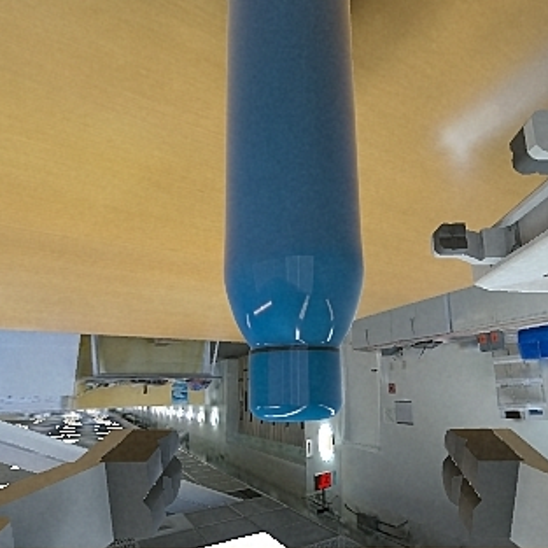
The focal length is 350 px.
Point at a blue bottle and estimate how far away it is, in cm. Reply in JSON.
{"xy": [289, 210], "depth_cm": 14.2}
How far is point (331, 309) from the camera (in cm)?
14.6
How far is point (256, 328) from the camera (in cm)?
14.8
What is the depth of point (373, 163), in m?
0.368
